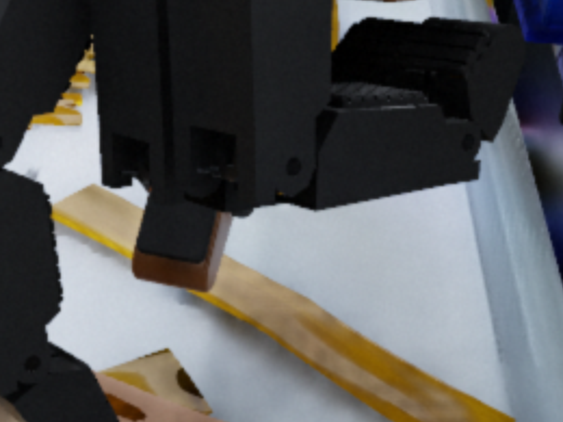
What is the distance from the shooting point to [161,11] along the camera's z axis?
0.784ft

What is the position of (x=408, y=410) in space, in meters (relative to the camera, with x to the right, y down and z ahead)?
(0.043, 0.067, 0.399)

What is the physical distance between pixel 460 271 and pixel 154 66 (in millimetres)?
253

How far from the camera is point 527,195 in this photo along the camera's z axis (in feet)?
1.723

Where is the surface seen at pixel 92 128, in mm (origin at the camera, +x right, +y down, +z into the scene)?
(-82, -35, 524)

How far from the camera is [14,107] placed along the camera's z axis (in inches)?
10.08

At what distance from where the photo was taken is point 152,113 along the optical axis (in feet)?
0.808

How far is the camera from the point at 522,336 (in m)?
0.443

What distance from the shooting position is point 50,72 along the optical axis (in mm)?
260

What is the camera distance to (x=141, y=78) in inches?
9.72

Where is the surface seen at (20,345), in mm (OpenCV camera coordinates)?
(-58, 30, 269)

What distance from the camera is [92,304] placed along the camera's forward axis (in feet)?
1.424

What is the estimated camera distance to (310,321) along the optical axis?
430 mm
